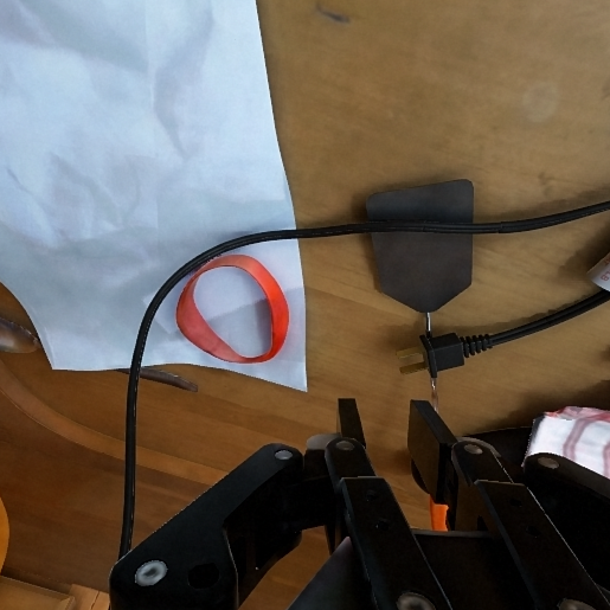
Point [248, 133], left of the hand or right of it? left
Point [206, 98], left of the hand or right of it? left
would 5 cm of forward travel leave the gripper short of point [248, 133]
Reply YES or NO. NO
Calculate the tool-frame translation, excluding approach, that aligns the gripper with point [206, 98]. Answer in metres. 0.077 m to the left, 0.137 m up
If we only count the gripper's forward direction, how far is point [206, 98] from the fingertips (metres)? 0.037 m
